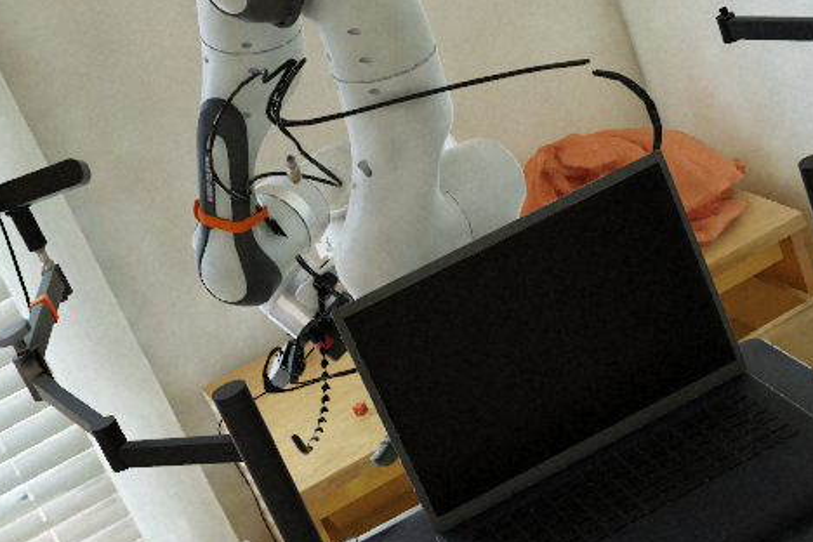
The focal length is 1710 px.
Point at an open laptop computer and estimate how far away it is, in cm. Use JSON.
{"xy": [568, 473], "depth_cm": 164.0}
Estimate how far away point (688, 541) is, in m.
1.47
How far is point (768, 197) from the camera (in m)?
2.60
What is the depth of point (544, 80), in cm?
273.6
